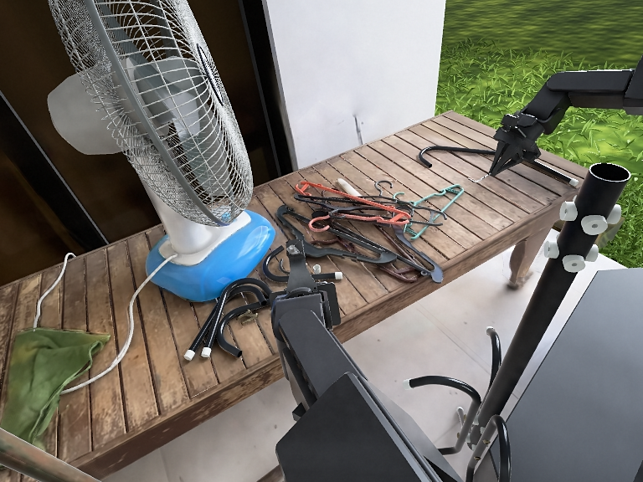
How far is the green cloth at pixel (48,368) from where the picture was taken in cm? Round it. 65
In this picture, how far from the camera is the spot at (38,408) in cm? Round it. 59
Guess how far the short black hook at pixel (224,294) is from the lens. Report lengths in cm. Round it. 71
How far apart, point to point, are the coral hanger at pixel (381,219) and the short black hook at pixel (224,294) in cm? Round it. 37
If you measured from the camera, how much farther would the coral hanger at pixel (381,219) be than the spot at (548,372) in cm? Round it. 18
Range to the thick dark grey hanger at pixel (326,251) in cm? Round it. 78
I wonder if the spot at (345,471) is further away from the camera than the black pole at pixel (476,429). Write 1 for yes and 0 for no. 0
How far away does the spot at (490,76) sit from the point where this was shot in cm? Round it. 247
